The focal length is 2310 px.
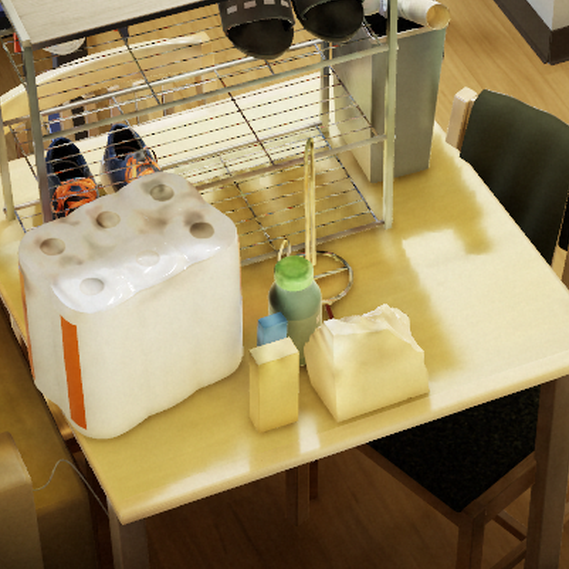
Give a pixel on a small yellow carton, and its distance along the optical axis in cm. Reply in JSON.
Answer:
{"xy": [274, 410], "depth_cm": 373.4}

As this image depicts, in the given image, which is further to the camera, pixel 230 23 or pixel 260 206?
pixel 260 206

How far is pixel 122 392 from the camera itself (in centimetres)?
369.5

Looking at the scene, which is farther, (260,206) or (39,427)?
(260,206)

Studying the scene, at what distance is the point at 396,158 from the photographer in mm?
4150

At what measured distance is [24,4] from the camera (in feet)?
11.682

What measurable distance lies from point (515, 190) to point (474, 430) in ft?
1.449

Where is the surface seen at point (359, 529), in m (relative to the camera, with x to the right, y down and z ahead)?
(0.149, 0.486, 4.576)

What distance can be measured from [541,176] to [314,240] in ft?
1.510

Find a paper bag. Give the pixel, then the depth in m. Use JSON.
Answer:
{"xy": [352, 349], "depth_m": 3.665}

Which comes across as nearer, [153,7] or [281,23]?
[153,7]

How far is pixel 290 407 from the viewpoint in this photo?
147.43 inches

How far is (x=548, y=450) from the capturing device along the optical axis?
159.71 inches

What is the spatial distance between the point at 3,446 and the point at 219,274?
1.430ft

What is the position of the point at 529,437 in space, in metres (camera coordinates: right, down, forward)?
(0.440, 0.275, 4.143)

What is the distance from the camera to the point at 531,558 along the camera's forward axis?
4.301 m

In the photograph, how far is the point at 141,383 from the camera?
12.202 feet

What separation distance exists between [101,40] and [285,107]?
144.6 cm

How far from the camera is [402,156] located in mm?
4153
